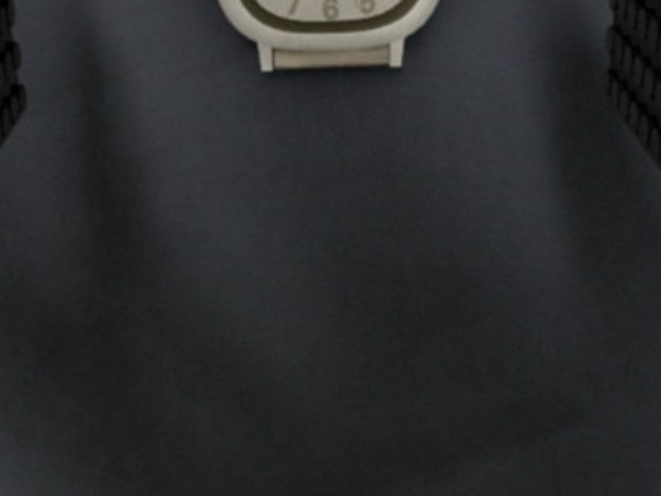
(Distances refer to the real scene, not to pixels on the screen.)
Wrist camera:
Distance from pixel (179, 404) to pixel (627, 473)? Reply in plain English.
Somewhere around 2.8in.
How far apart are pixel (366, 45) and pixel (618, 4) in real space, point to point? Reply in plain English.
Best guess: 2.1in.
Say whether pixel (137, 387) is located less than 20in from the camera that shot this. Yes or no?
Yes.
camera distance: pixel (95, 310) less than pixel (618, 4)? Yes or no?
No.
From where this photo was taken, how far away is pixel (179, 404)? Reply in plain English.
I'd say 7.4in.
In three-dimensional space, how far apart are pixel (95, 310) and pixel (638, 273)? Reply in plain English.
They're about 3.4in apart.
